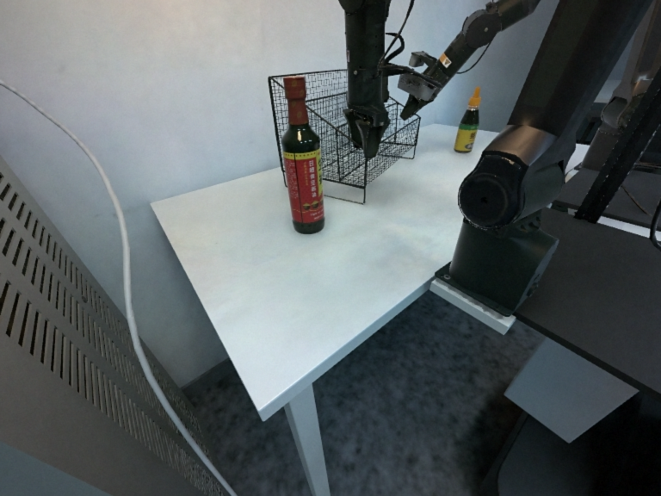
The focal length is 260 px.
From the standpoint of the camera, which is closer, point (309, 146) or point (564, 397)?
point (309, 146)

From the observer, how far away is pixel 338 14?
720 mm

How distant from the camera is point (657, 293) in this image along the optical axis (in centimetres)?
30.8

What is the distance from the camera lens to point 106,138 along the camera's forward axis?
1.740 ft

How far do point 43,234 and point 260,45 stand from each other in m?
0.591

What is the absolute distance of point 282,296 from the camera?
0.360 meters

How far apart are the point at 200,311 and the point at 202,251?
1.596 ft

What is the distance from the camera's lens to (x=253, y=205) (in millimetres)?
596

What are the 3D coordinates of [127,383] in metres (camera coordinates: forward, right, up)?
(0.423, -0.329, -0.220)

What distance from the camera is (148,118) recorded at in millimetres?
559

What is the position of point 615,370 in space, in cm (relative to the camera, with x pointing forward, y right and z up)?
(23.9, 26.2, -11.3)

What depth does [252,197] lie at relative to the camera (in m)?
0.630

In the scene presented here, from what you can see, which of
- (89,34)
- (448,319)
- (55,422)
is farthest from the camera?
(448,319)

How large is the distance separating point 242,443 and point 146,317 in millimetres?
517

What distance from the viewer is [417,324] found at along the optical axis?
121.1 cm

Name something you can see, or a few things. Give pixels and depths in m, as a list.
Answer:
- seasoning bottle [298, 142]: 0.386 m
- black wire rack [352, 201]: 0.584 m

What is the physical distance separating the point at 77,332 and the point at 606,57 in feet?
1.980

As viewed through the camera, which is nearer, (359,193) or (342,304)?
(342,304)
